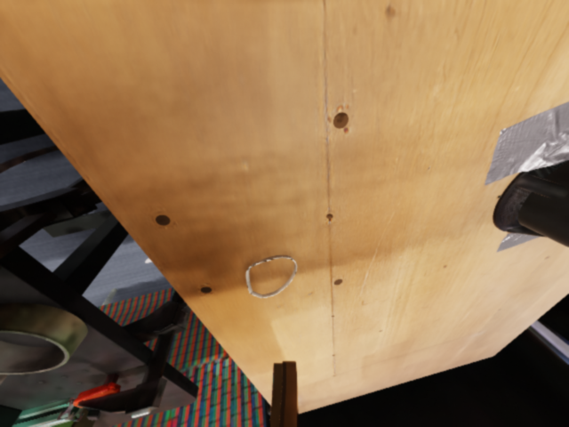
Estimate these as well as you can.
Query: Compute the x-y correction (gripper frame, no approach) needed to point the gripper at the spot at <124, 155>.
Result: left: 88 mm, up: 113 mm
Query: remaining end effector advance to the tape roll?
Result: 65 mm
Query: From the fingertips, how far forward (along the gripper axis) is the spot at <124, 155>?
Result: 28 mm
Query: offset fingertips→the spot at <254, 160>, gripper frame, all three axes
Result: left: 19 mm, up: 111 mm, forward: 42 mm
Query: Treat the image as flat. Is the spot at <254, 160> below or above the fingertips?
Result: above
